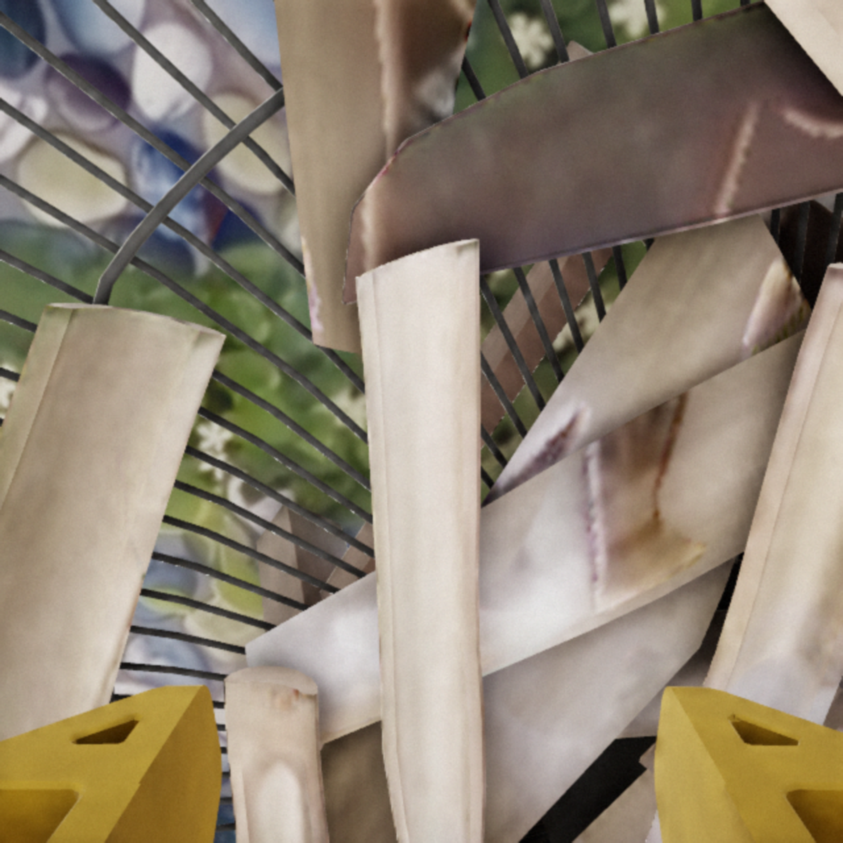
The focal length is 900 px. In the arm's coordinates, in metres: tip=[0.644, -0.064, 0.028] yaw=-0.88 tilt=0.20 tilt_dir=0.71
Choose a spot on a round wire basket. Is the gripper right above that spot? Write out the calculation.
Round wire basket: pixel (127, 252)
Where the gripper would land: (443, 484)
Error right in the image ≈ -0.055 m
Error up in the image ≈ 0.040 m
Image right, in the arm's axes = (cos(yaw), sin(yaw)) = (cos(-0.88), sin(-0.88)) = (0.637, -0.771)
Image up, in the arm's axes = (-sin(yaw), cos(yaw)) = (0.771, 0.637)
Move = error right * image right + error up * image up = -0.055 * (0.637, -0.771) + 0.040 * (0.771, 0.637) = (-0.004, 0.068) m
New position = tip + move = (0.644, -0.064) + (-0.004, 0.068) = (0.640, 0.004) m
Length of the move = sqrt((-0.004)^2 + 0.068^2) = 0.068 m
Lined up (within 0.02 m)? 0.068 >= 0.02, so no
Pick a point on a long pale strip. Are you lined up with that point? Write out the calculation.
Long pale strip: pixel (405, 328)
Where the gripper would land: (443, 484)
Error right in the image ≈ -0.005 m
Error up in the image ≈ 0.028 m
Image right, in the arm's axes = (cos(yaw), sin(yaw)) = (cos(-0.88), sin(-0.88)) = (0.637, -0.771)
Image up, in the arm's axes = (-sin(yaw), cos(yaw)) = (0.771, 0.637)
Move = error right * image right + error up * image up = -0.005 * (0.637, -0.771) + 0.028 * (0.771, 0.637) = (0.018, 0.022) m
New position = tip + move = (0.644, -0.064) + (0.018, 0.022) = (0.662, -0.042) m
Length of the move = sqrt(0.018^2 + 0.022^2) = 0.028 m
Lined up (within 0.02 m)? 0.028 >= 0.02, so no
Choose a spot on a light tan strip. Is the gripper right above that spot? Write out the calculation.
Light tan strip: pixel (275, 696)
Where the gripper would land: (443, 484)
Error right in the image ≈ -0.031 m
Error up in the image ≈ -0.043 m
Image right, in the arm's axes = (cos(yaw), sin(yaw)) = (cos(-0.88), sin(-0.88)) = (0.637, -0.771)
Image up, in the arm's axes = (-sin(yaw), cos(yaw)) = (0.771, 0.637)
Move = error right * image right + error up * image up = -0.031 * (0.637, -0.771) + (-0.043) * (0.771, 0.637) = (-0.053, -0.003) m
New position = tip + move = (0.644, -0.064) + (-0.053, -0.003) = (0.591, -0.067) m
Length of the move = sqrt((-0.053)^2 + (-0.003)^2) = 0.053 m
Lined up (within 0.02 m)? 0.053 >= 0.02, so no
